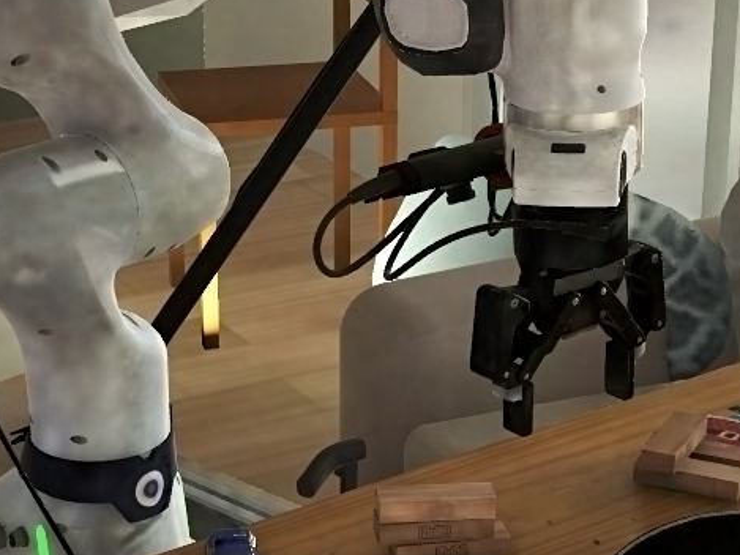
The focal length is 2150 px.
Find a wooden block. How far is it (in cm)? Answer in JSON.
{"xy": [441, 497], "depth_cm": 137.9}
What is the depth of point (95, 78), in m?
1.606
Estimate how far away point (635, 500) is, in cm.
148.3
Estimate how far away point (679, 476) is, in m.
1.495
